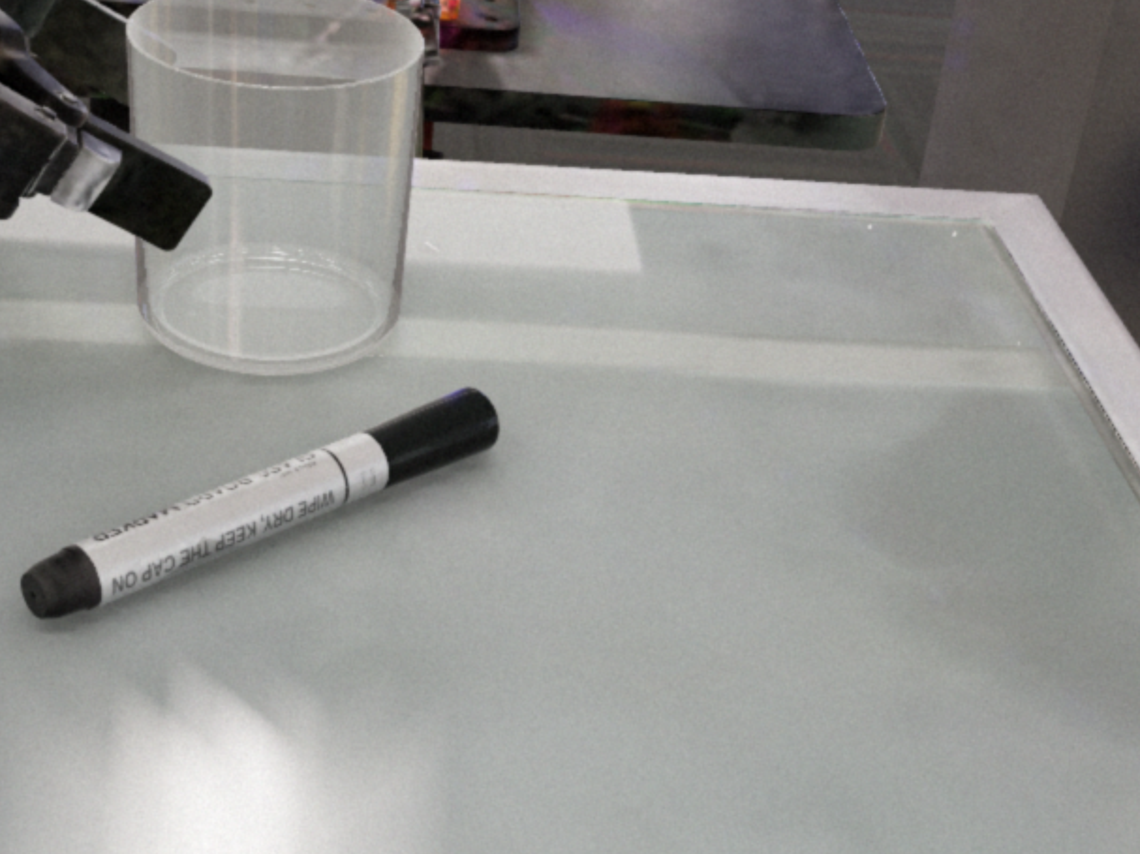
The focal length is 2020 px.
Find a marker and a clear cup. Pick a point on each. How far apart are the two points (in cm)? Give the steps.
Marker: at (239, 507), depth ≈ 48.8 cm
Clear cup: at (250, 276), depth ≈ 55.0 cm
Gap across the image ≈ 6.1 cm
Depth gap = 55.0 - 48.8 = 6.2 cm
Distance = √(gap across the image² + depth gap²) = √(6.1² + 6.2²) = 8.7 cm
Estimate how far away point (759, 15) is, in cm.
92.4
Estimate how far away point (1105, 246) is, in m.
2.146
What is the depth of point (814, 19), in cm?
92.7
